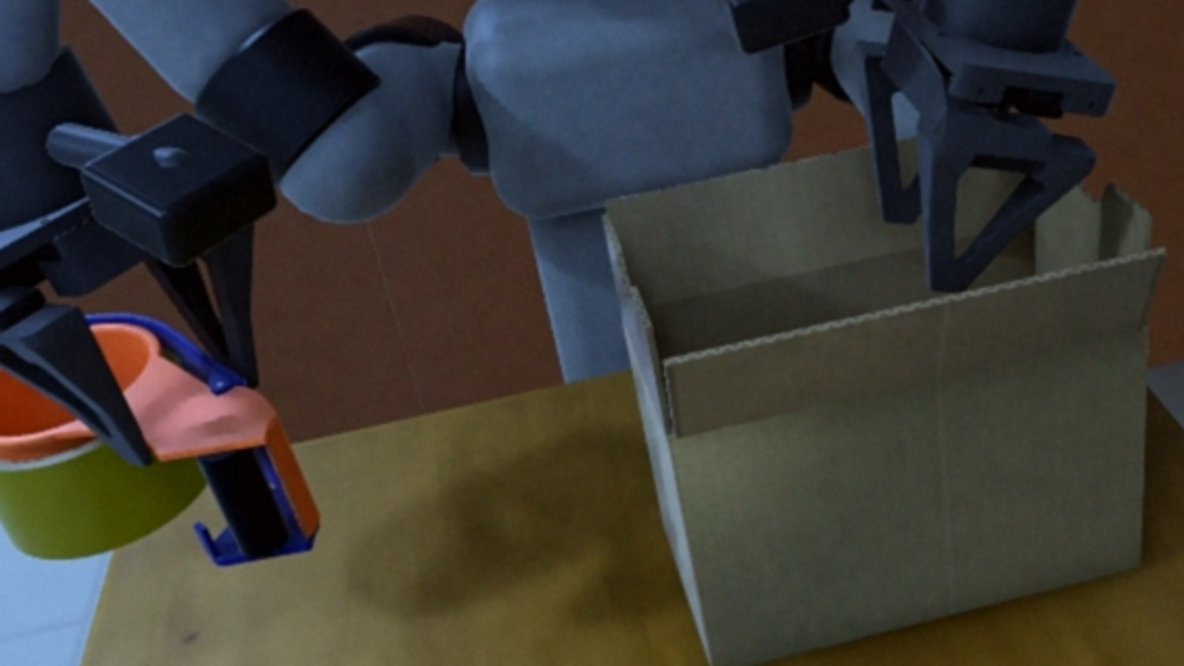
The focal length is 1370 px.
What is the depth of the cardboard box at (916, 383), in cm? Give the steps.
Physical span ≈ 20.6 cm
Opposite edges: (647, 440), (1148, 336)
Span in the image = √((1148 - 647)² + (440 - 336)²) = 512 px
Depth = focal length · physical span / span in the image = 1370 · 20.6 / 512 = 55.1 cm
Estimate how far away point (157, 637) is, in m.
0.66
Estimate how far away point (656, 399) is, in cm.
53.1
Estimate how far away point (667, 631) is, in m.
0.62
